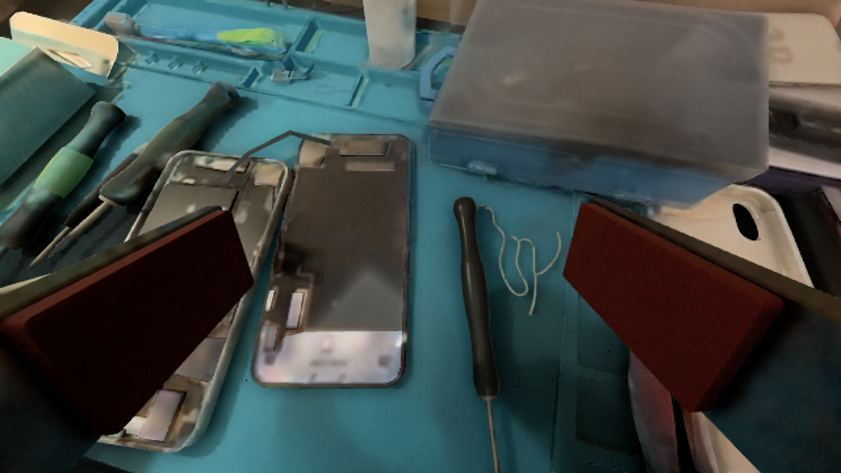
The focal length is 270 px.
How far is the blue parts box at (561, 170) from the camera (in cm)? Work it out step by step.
True size ≈ 16.3 cm
Edges: (428, 147), (710, 196)
Apparent size = √((710 - 428)² + (196 - 147)²) = 286 px
Depth = focal length × true size / apparent size = 270 × 16.3 / 286 = 15.4 cm
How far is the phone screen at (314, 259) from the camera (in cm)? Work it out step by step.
True size ≈ 15.1 cm
Edges: (311, 388), (317, 132)
Apparent size = √((317 - 311)² + (388 - 132)²) = 256 px
Depth = focal length × true size / apparent size = 270 × 15.1 / 256 = 15.9 cm
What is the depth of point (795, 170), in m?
0.174
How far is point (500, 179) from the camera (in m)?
0.177
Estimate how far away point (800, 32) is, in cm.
17.0
